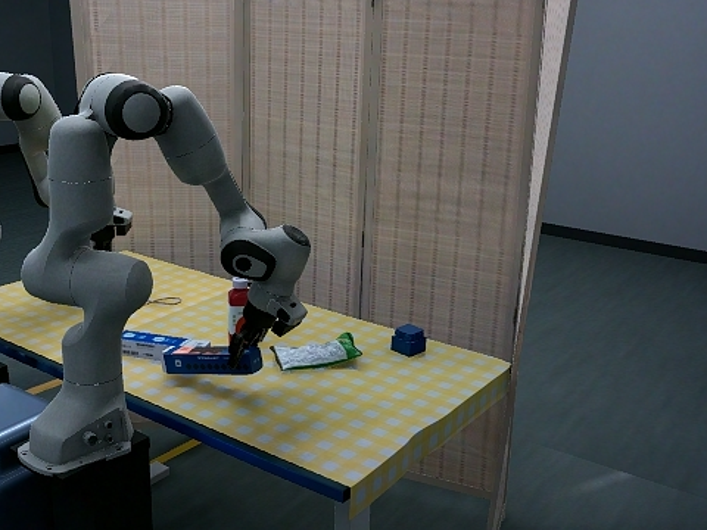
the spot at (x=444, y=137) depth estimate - 2.51 m
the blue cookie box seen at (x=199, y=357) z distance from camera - 1.89 m
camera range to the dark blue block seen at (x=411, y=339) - 2.13 m
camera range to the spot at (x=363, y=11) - 2.51 m
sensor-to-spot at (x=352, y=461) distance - 1.66 m
